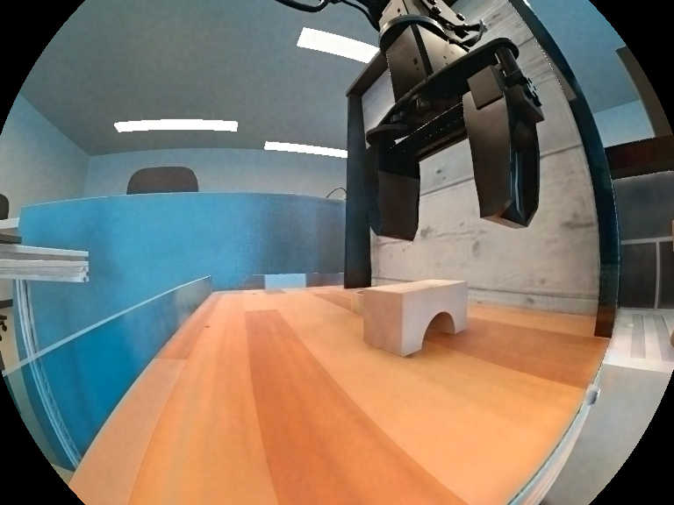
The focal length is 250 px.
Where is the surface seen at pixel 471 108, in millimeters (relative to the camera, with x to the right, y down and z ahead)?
(44, -47, 62)

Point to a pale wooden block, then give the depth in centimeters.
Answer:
(408, 309), 10.3 centimeters

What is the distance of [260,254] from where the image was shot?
453mm

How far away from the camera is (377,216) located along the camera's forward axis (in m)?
0.115

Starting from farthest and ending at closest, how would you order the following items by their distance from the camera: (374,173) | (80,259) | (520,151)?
1. (80,259)
2. (374,173)
3. (520,151)

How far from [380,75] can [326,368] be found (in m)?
0.431

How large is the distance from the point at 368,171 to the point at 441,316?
9.0cm

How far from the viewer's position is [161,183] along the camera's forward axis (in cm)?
106.7

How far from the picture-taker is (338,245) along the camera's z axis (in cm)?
51.7

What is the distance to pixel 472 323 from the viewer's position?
0.141 meters

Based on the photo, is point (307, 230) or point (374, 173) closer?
point (374, 173)

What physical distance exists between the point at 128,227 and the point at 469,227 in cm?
55.6

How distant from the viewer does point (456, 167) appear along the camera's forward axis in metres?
0.223

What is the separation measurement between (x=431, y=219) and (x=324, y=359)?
21.4 cm

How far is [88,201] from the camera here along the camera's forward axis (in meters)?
0.321

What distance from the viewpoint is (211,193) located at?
43.5 cm

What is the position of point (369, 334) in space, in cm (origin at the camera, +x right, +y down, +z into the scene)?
(1.7, 4.2, 12.0)

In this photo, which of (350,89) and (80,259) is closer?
(80,259)
